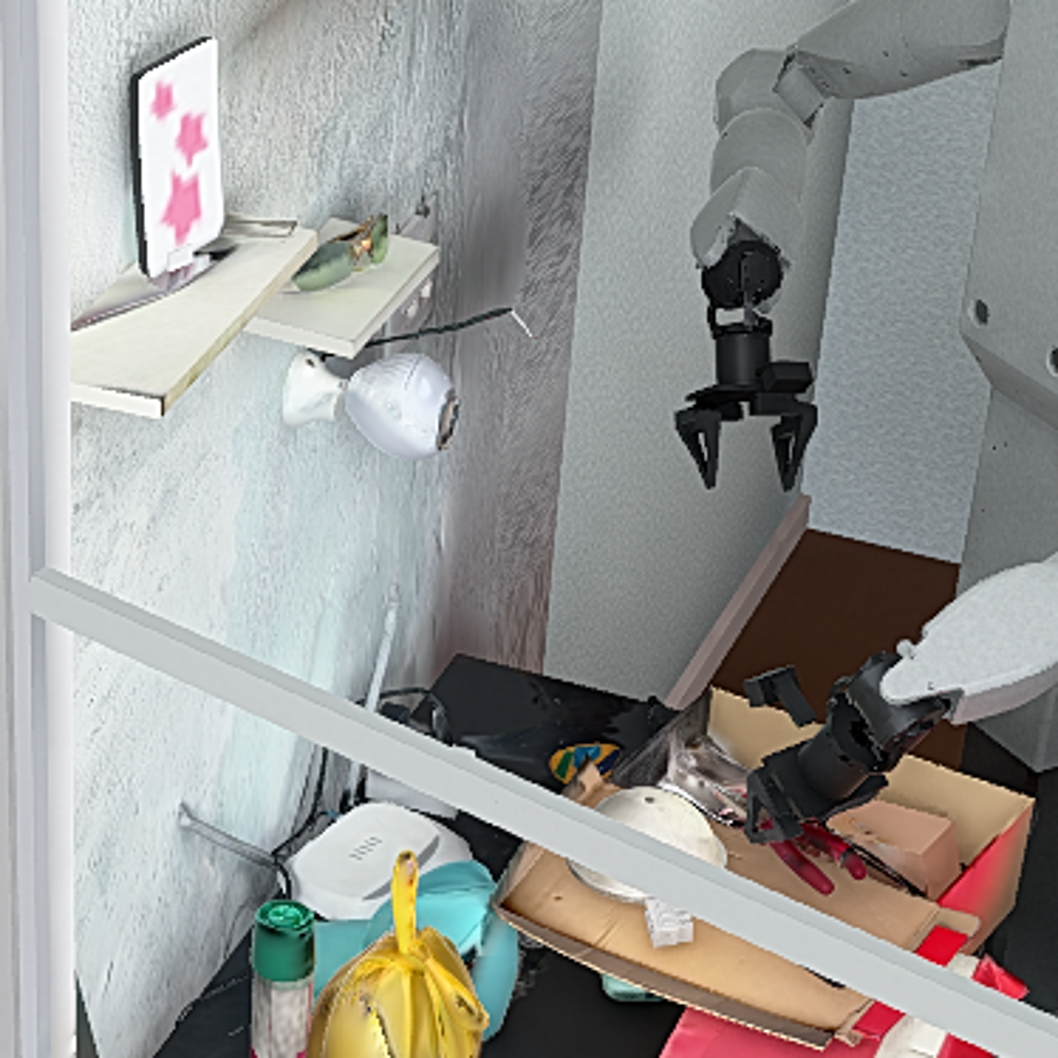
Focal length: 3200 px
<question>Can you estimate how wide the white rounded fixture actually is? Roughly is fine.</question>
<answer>0.1 m</answer>
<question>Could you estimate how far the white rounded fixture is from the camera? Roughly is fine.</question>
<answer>2.8 m</answer>
